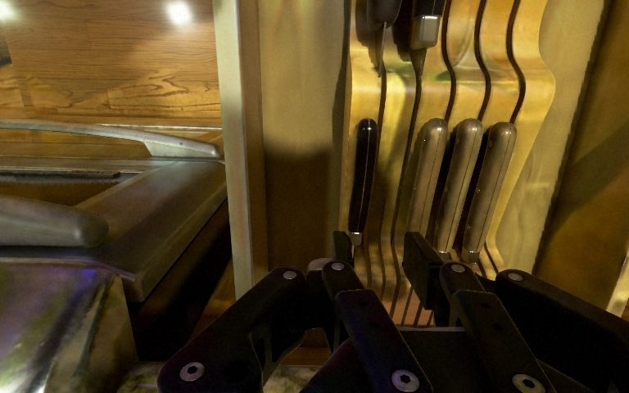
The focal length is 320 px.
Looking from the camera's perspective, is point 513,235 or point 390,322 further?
point 513,235

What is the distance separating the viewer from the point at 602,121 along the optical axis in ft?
0.81

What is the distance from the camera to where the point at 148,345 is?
0.23 m

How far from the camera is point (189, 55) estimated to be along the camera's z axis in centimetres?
96.4

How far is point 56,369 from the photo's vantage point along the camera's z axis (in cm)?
15.1

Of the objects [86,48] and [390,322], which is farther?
[86,48]

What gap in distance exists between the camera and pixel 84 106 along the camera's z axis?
101.1 cm

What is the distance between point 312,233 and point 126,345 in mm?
166

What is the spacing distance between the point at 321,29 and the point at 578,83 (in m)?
0.21

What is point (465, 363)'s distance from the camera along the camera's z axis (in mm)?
80

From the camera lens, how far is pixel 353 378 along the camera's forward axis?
7.5 centimetres

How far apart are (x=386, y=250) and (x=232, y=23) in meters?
0.20

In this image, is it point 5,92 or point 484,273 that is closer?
point 484,273

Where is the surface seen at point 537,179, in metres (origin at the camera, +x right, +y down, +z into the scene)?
(0.199, -0.015, 0.285)

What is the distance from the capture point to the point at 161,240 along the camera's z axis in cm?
25.0

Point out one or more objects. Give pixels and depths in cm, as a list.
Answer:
- paring knife [370, 146]: 21.1 cm
- steak knife [478, 232]: 23.8 cm

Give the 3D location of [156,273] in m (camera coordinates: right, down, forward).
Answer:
(-0.113, 0.056, 0.230)

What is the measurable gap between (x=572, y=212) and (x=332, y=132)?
215 millimetres
